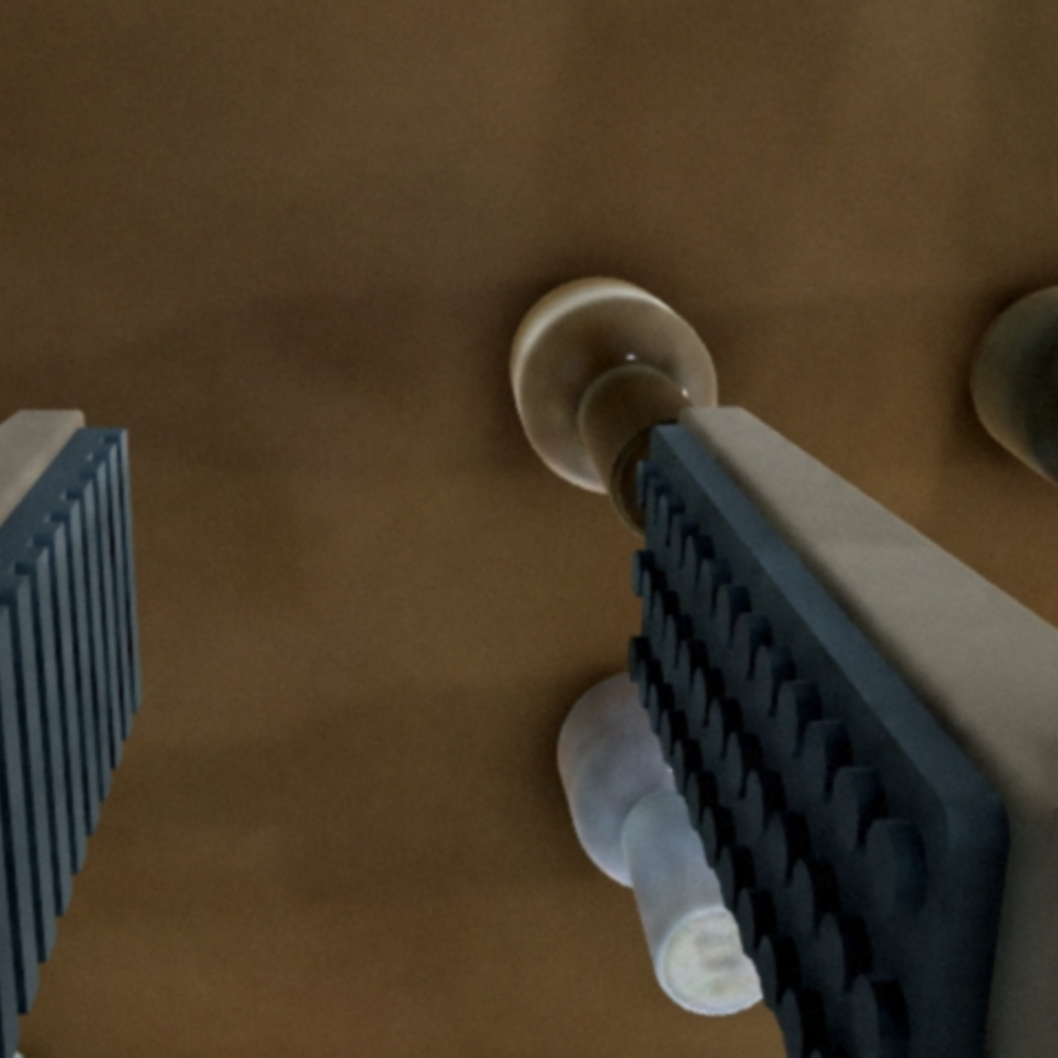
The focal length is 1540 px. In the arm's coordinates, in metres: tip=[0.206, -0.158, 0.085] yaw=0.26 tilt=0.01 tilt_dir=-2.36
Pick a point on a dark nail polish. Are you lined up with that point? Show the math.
Dark nail polish: at (1032, 364)
Going straight down, the gripper lands at: (385, 263)
Offset right in the image ≈ 0.095 m
Offset up in the image ≈ -0.012 m
Image right, in the arm's axes = (cos(yaw), sin(yaw)) = (cos(0.26), sin(0.26)) = (0.966, 0.257)
Image up, in the arm's axes = (-sin(yaw), cos(yaw)) = (-0.257, 0.966)
Move = offset right × image right + offset up × image up = 0.095 × (0.966, 0.257) + (-0.012) × (-0.257, 0.966) = (0.095, 0.013) m
Goal = tip + move = (0.206, -0.158) + (0.095, 0.013) = (0.301, -0.145) m
Length of the move = √(0.095² + 0.013²) = 0.096 m
Lined up (within 0.02 m)? 0.096 ≥ 0.02, so no
